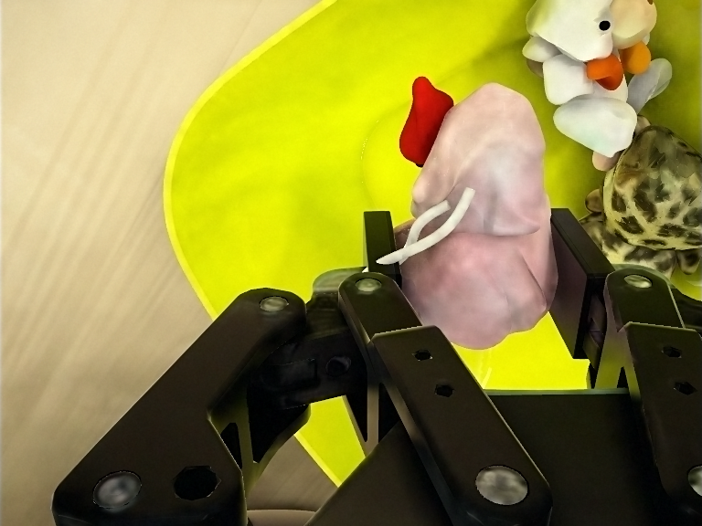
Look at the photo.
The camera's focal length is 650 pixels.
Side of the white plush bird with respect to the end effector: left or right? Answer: right
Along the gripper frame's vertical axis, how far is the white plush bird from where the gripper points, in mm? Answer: up: 44
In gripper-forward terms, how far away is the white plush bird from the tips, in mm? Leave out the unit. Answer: 45
